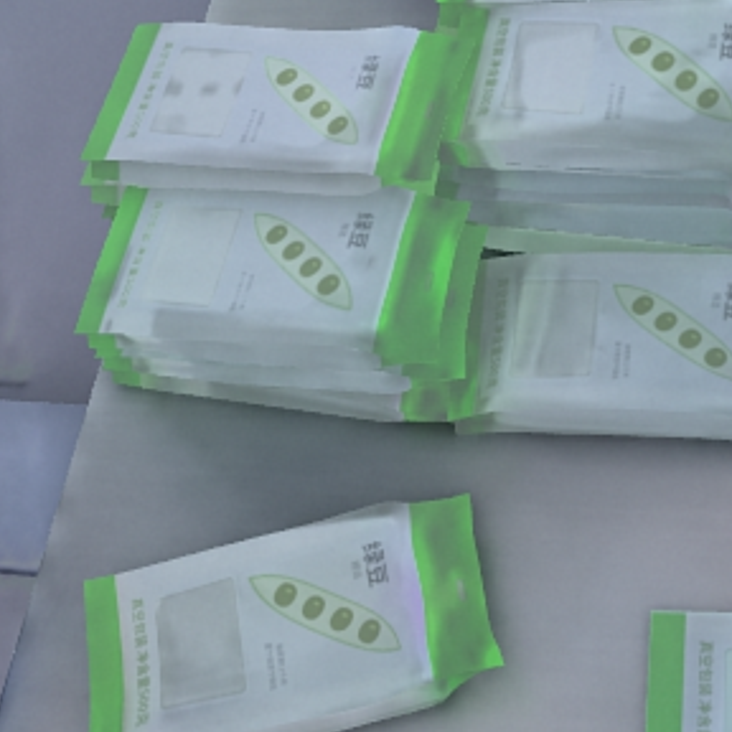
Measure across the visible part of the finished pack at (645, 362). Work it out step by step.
Physical span ≈ 14.0 cm
Edge pixels: (643, 437), (648, 252)
Span in pixels = sqrt((648 - 643)^2 + (437 - 252)^2) = 185 px
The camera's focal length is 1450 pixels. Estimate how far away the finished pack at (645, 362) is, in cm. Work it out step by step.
Distance from the camera = focal length * physical span / span in pixels = 1450 * 14.0 / 185 = 109.7 cm
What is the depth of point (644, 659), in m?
0.940
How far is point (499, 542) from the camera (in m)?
0.997
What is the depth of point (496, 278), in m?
1.069
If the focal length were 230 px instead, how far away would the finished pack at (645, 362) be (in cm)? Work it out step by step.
Distance from the camera = focal length * physical span / span in pixels = 230 * 14.0 / 185 = 17.4 cm
